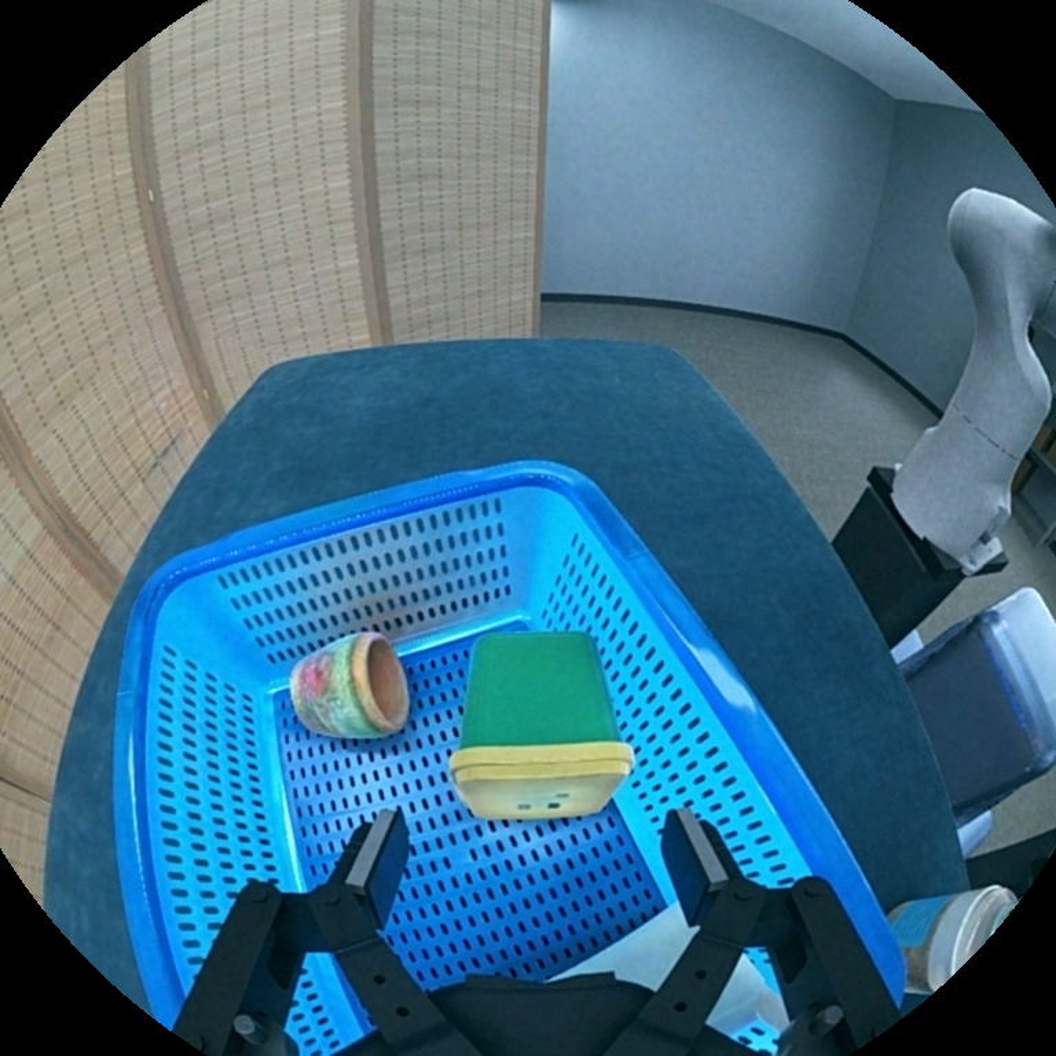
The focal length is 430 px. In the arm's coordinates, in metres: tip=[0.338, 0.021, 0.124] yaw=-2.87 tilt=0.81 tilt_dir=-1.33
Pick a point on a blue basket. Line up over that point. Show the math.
Blue basket: pixel (184, 626)
Spot straight below the gripper: (528, 836)
Gap right in the image ~ -0.193 m
Gap up in the image ~ 0.075 m
Image right, in the arm's axes = (cos(yaw), sin(yaw)) = (cos(-2.87), sin(-2.87)) = (-0.963, -0.268)
Image up, in the arm's axes = (-sin(yaw), cos(yaw)) = (0.268, -0.963)
Move = gap right * image right + gap up * image up = -0.193 * (-0.963, -0.268) + 0.075 * (0.268, -0.963) = (0.206, -0.021) m
New position = tip + move = (0.338, 0.021) + (0.206, -0.021) = (0.544, 0.000) m
Distance to move = sqrt(0.206**2 + (-0.021)**2) = 0.207 m
Lined up before moving (within 0.02 m)? 0.207 >= 0.02, so no
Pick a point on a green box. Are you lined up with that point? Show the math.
Green box: pixel (554, 690)
Spot straight below the gripper: (528, 836)
Gap right in the image ~ 0.009 m
Gap up in the image ~ 0.056 m
Image right, in the arm's axes = (cos(yaw), sin(yaw)) = (cos(-2.87), sin(-2.87)) = (-0.963, -0.268)
Image up, in the arm's axes = (-sin(yaw), cos(yaw)) = (0.268, -0.963)
Move = gap right * image right + gap up * image up = 0.009 * (-0.963, -0.268) + 0.056 * (0.268, -0.963) = (0.006, -0.056) m
New position = tip + move = (0.338, 0.021) + (0.006, -0.056) = (0.344, -0.035) m
Distance to move = sqrt(0.006**2 + (-0.056)**2) = 0.056 m
Lined up (within 0.02 m)? 0.056 >= 0.02, so no
